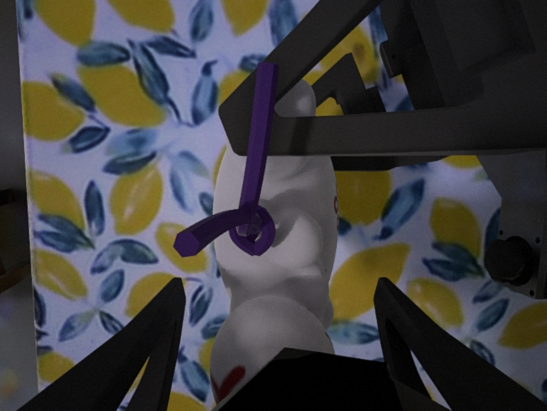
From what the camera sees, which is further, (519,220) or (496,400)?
(519,220)

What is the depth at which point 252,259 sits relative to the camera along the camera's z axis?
121 millimetres

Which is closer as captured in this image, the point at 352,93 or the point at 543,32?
the point at 543,32

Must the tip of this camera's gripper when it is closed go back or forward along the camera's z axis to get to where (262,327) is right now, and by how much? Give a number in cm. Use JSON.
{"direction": "back", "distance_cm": 3.9}

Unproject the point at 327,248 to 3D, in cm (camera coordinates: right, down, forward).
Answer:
(2.2, 1.7, 13.2)

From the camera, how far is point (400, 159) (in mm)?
175

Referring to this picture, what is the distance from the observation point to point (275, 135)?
89mm

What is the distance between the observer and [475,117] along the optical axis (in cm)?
7.6

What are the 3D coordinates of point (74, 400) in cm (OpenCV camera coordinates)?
(-4.4, 4.3, 7.3)

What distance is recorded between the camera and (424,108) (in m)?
0.175

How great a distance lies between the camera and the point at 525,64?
0.071m

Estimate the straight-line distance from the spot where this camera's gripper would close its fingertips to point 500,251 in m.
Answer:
0.092

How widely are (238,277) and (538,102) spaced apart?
103 mm

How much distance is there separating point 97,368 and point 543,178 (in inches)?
6.23

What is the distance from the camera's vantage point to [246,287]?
0.123m

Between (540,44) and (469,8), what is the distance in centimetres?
1.8

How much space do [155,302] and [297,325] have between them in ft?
0.160

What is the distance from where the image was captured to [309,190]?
12.1 cm

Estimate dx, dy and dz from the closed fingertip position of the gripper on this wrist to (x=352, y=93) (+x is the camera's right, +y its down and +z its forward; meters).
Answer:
(0.041, -0.094, 0.047)

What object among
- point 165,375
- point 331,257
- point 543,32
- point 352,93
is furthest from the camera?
point 352,93

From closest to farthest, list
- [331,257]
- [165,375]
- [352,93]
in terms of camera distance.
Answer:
[165,375] → [331,257] → [352,93]

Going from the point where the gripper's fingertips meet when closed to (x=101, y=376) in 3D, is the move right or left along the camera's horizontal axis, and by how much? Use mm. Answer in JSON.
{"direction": "left", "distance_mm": 44}

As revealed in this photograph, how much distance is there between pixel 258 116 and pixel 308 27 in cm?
3.2

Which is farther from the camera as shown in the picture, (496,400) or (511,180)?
(511,180)

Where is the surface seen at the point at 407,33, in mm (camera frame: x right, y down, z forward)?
(50, -64, 124)

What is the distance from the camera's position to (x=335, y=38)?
84 mm
